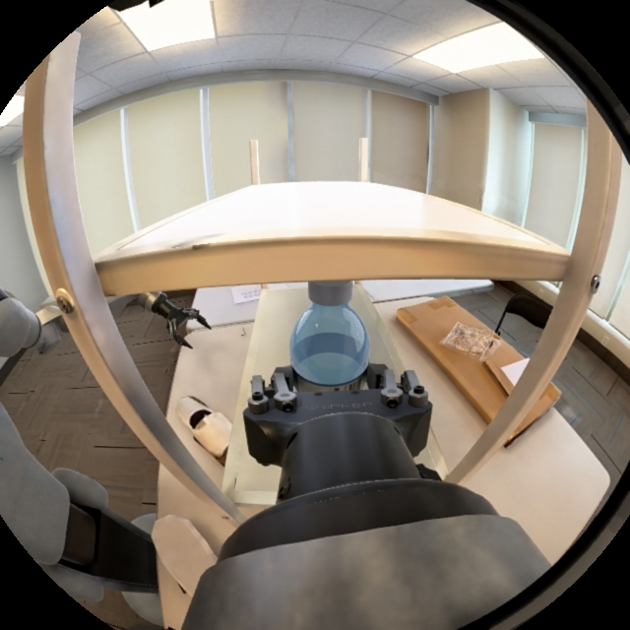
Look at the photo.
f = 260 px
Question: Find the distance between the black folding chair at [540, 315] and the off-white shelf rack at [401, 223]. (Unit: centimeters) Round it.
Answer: About 165 centimeters.

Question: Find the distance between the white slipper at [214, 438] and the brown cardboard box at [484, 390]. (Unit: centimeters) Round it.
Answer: About 78 centimeters.

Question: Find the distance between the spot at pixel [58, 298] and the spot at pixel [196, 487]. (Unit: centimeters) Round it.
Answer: About 16 centimeters.

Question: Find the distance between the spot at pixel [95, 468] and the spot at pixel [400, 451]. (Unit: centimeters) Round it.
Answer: About 198 centimeters.

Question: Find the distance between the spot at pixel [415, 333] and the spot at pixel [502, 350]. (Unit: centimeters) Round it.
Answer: About 35 centimeters.

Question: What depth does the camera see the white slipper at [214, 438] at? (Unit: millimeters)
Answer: About 550 millimeters.

